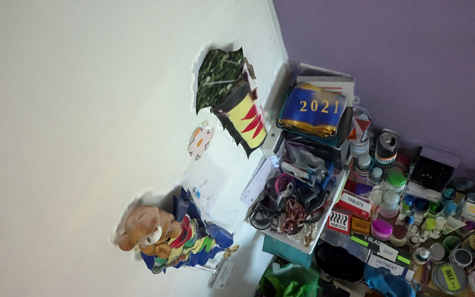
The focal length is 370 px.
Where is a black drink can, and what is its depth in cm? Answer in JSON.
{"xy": [386, 154], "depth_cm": 104.9}
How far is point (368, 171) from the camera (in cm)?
116.8
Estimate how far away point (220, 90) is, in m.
0.719
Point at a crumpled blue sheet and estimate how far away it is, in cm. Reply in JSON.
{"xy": [402, 286], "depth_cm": 110.9}
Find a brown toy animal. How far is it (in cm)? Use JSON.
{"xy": [154, 231], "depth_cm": 61.6}
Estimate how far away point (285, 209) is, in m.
1.123
